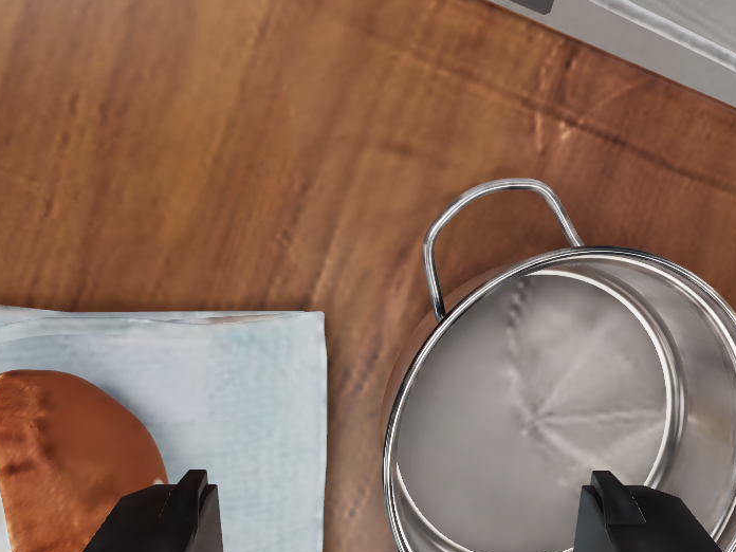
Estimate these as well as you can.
Query: Find the depth of the surface at (620, 527). Answer in cm. Just the number.
Result: 10.2
Query: Judging from the image, how far is the surface at (553, 430) from the surface at (620, 527)? Answer in cm. Just the number.
Result: 12.5
Query: Guess how far the surface at (553, 430) is from the lens. Answer in cm. Just the number.
Result: 22.5
Query: Find the real distance, not the image one, between the surface at (642, 492) and the surface at (648, 337). Answer in cm. Just the number.
Result: 12.5
